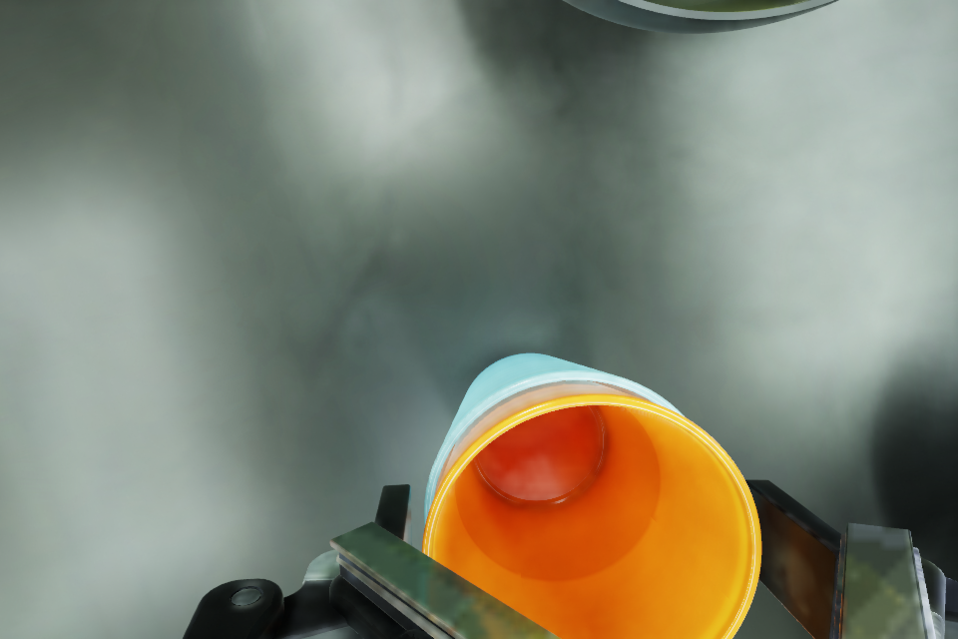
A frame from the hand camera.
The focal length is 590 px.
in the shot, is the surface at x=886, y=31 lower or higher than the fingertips higher
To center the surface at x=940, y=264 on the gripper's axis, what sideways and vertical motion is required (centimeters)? right: 16.0 cm, up: 6.2 cm
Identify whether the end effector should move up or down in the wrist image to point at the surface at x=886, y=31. up
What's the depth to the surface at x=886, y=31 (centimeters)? 21.8 cm
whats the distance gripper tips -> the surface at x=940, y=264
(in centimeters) 18.6 cm
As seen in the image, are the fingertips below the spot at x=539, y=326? yes
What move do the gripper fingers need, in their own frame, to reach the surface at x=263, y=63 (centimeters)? left: 10.1 cm, up: 13.7 cm, forward: 7.3 cm
